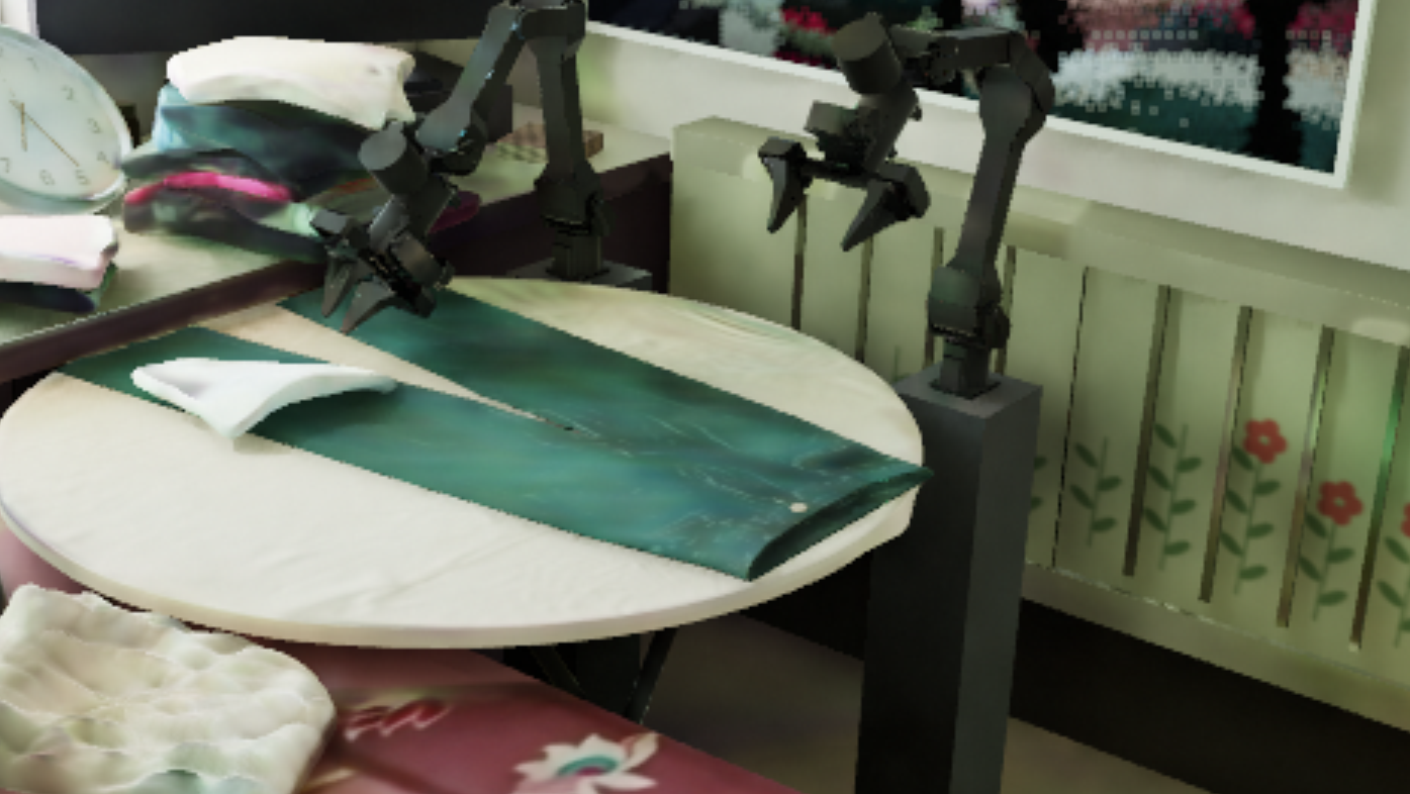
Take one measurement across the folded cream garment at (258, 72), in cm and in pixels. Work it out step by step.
Real size ≈ 28.2 cm
Edge pixels: (170, 61), (402, 90)
Apparent size = √((402 - 170)² + (90 - 61)²) = 234 px
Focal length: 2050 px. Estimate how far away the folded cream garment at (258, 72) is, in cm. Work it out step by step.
Depth = focal length · real size / apparent size = 2050 · 28.2 / 234 = 247.1 cm
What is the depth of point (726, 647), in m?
3.327
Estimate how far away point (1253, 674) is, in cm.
284.4
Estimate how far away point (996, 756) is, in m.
2.667
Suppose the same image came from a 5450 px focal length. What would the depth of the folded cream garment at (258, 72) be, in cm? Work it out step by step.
Depth = focal length · real size / apparent size = 5450 · 28.2 / 234 = 656.8 cm
